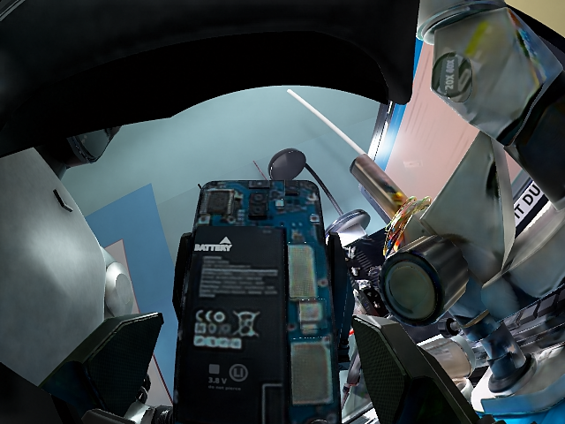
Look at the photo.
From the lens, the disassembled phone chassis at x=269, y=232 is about five inches away.
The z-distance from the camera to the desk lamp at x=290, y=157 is nineteen inches.
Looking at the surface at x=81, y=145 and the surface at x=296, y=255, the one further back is the surface at x=81, y=145.
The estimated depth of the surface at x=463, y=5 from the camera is three inches.
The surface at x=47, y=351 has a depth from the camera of four inches.
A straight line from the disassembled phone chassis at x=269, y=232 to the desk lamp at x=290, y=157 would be fourteen inches long.
